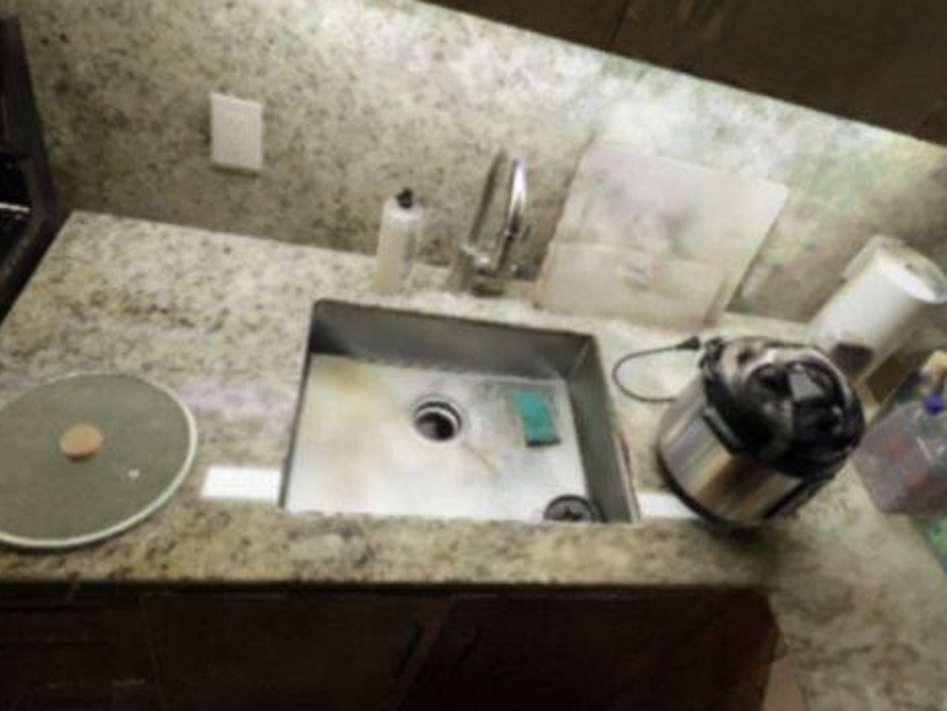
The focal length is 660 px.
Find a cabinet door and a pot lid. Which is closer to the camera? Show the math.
Cabinet door: pixel (345, 669), depth ≈ 109.4 cm
Pot lid: pixel (51, 436), depth ≈ 80.2 cm
Compare the depths: 80.2 < 109.4
Closer to the camera: pot lid
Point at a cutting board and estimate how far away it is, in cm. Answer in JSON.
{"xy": [675, 212], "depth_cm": 121.1}
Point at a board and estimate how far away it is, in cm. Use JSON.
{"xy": [666, 282], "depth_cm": 128.2}
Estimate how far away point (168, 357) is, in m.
0.940
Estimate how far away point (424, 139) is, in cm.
106.7
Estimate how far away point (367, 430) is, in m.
1.116
